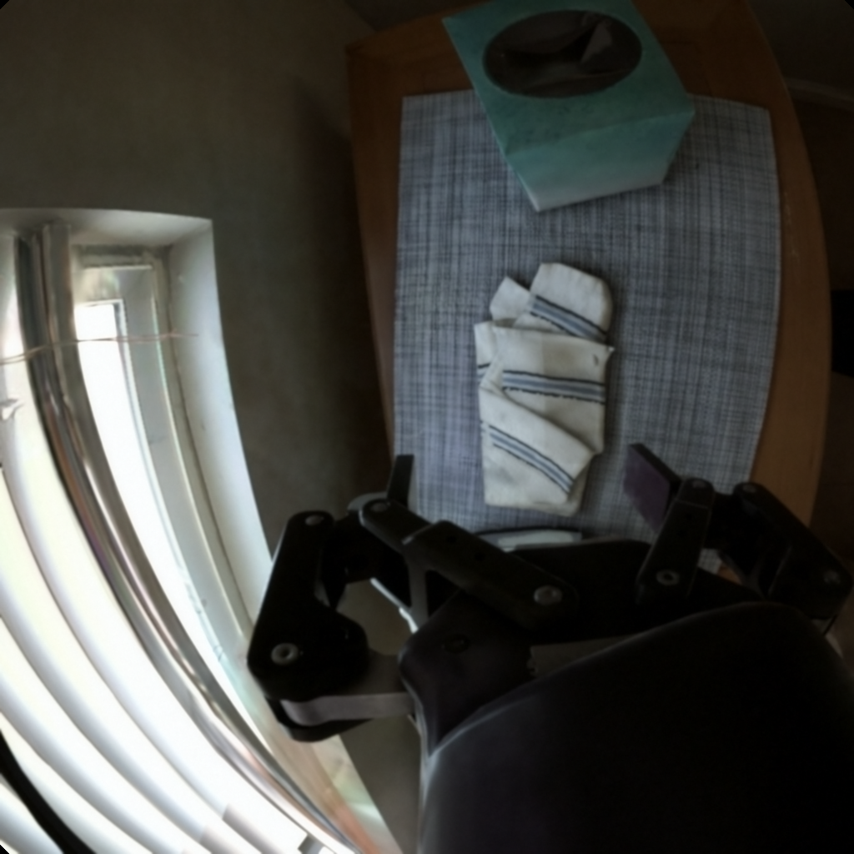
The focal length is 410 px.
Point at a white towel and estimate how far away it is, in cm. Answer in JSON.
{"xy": [543, 409], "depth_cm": 32.3}
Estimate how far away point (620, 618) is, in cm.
7.0
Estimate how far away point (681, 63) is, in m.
0.20
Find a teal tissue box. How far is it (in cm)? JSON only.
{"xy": [590, 60], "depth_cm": 15.4}
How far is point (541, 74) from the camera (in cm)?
23.3
